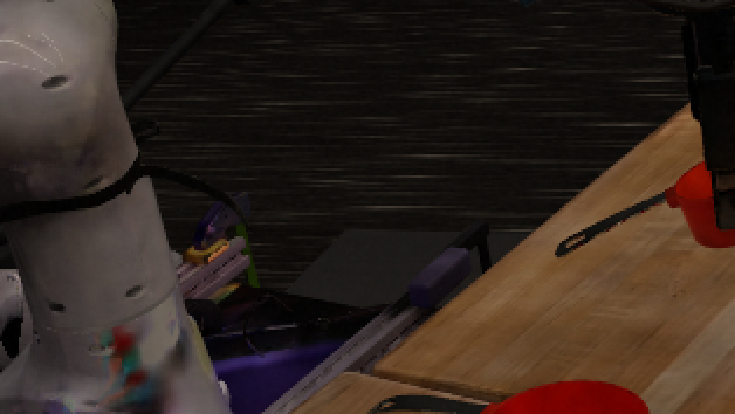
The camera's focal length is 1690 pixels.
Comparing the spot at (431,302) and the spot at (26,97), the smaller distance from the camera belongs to the spot at (26,97).
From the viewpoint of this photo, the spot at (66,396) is 1.24 meters away.
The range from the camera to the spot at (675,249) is 1.12 meters.
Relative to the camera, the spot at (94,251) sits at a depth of 1.19 meters.
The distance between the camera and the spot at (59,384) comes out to 1.25 meters.
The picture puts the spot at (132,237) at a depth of 1.21 meters.
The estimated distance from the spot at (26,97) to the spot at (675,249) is 0.43 meters.
